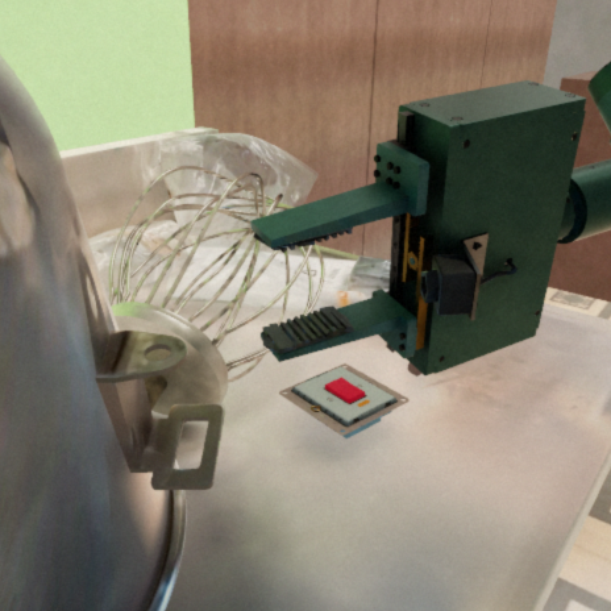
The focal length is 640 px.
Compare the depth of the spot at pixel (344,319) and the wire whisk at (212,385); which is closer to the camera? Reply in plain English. Should be the spot at pixel (344,319).
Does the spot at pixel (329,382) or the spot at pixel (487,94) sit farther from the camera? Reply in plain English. Looks like the spot at pixel (329,382).
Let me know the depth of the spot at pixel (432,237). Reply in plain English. 33.5 cm.
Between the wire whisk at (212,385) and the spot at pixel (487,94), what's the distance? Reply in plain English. Best guess: 29.9 cm.
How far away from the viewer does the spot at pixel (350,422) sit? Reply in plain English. The spot at pixel (350,422) sits about 52.7 cm away.
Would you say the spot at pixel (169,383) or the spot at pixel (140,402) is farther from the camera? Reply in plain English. The farther one is the spot at pixel (169,383).
